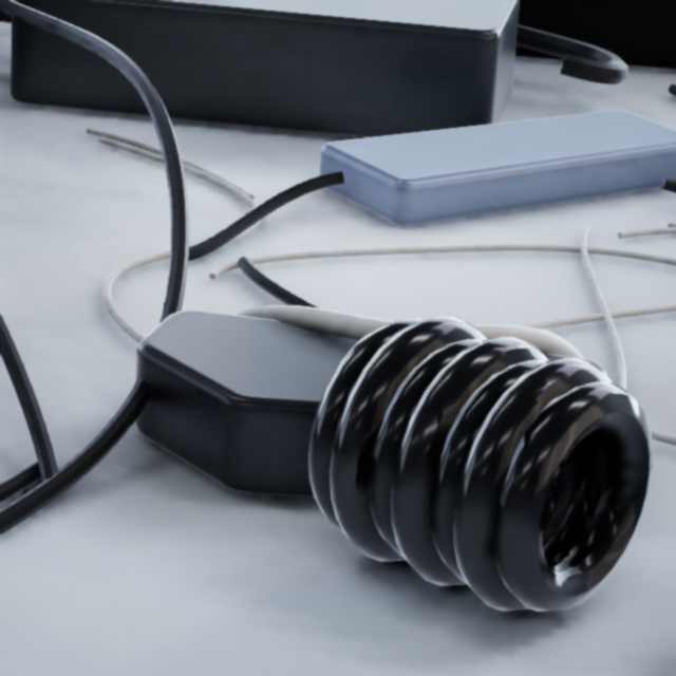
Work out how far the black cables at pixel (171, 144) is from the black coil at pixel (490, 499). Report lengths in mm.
231
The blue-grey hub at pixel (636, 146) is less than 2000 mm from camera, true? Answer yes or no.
Yes
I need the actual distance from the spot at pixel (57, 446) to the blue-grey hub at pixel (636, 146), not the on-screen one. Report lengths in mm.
307
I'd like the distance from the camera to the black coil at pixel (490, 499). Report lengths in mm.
587
